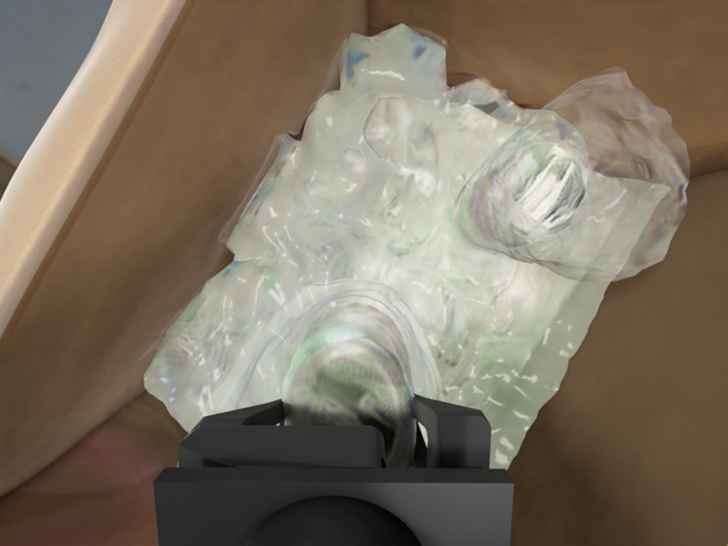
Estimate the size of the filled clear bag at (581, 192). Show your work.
Actual size ≈ 17.0 cm
Edges: (522, 127), (649, 266)
Apparent size = √((649 - 522)² + (266 - 127)²) = 188 px
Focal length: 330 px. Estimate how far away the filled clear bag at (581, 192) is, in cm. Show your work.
Distance = focal length × actual size / apparent size = 330 × 17.0 / 188 = 29.8 cm
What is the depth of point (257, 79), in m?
0.27
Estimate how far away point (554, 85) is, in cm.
35.5
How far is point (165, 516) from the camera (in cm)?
9.5
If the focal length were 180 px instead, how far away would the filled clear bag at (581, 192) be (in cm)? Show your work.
Distance = focal length × actual size / apparent size = 180 × 17.0 / 188 = 16.3 cm
